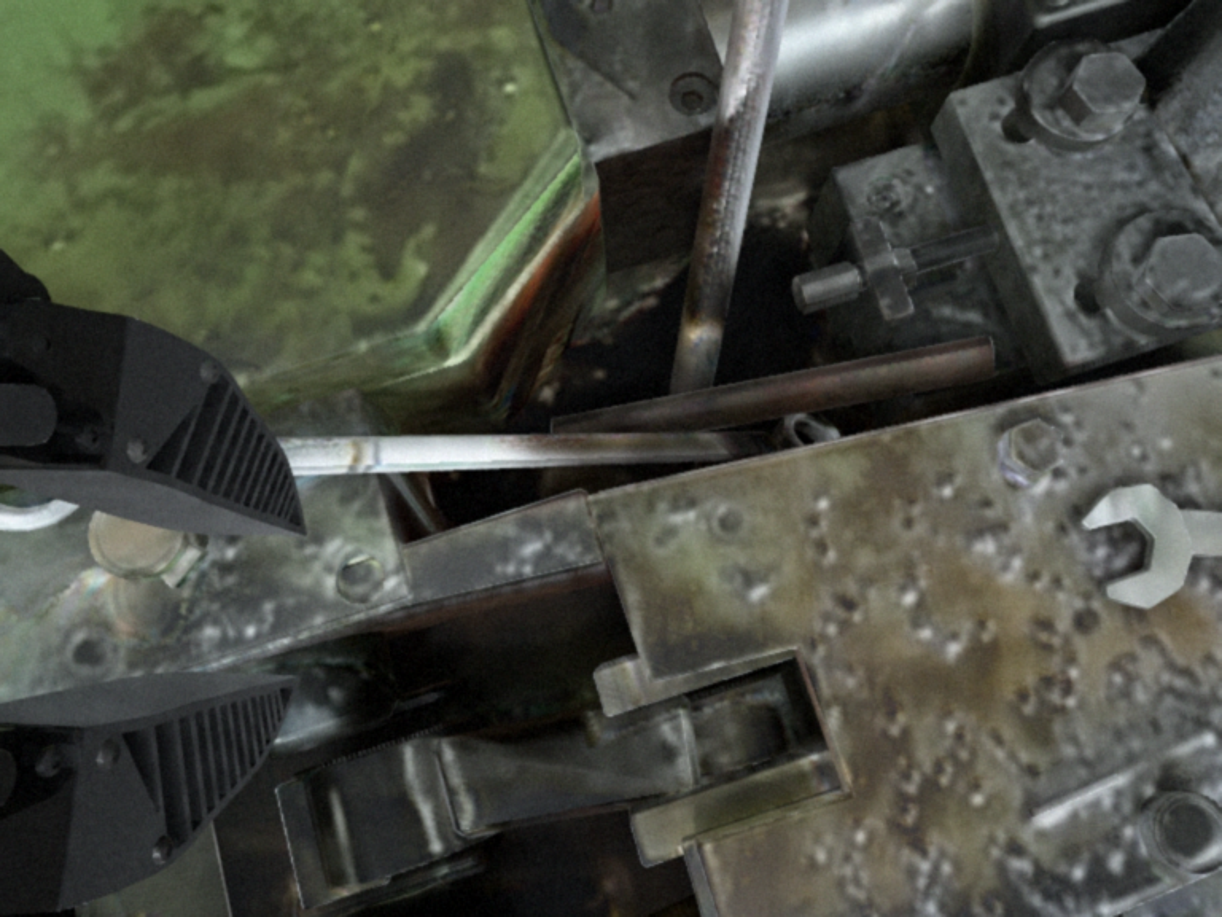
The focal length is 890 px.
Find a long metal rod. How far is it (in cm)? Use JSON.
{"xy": [742, 67], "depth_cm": 28.6}
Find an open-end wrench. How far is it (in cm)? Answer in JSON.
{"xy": [1168, 529], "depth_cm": 26.7}
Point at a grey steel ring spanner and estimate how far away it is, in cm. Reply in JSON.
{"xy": [369, 451], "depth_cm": 27.7}
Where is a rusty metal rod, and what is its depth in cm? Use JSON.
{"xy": [953, 368], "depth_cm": 32.6}
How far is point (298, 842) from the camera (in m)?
0.312
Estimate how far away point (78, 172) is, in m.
0.276
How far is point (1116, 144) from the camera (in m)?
0.322
